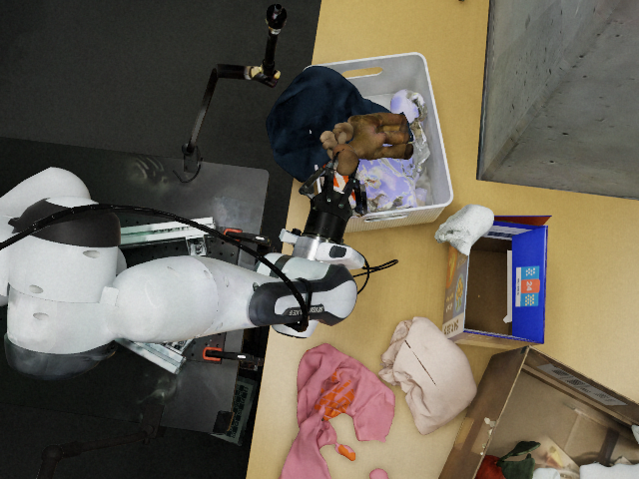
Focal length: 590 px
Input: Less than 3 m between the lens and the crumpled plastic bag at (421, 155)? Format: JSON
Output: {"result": true}
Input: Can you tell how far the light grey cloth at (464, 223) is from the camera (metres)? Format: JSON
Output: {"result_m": 1.19}
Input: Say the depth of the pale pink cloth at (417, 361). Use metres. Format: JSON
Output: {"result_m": 1.28}
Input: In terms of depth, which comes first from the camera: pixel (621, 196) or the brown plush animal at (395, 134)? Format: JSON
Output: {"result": "brown plush animal at (395, 134)"}
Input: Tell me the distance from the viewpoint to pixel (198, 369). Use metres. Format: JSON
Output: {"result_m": 1.27}
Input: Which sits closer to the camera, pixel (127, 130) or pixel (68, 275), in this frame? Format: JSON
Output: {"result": "pixel (68, 275)"}
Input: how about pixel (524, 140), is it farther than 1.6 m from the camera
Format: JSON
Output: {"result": false}
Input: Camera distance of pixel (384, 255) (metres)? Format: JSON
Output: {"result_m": 1.42}
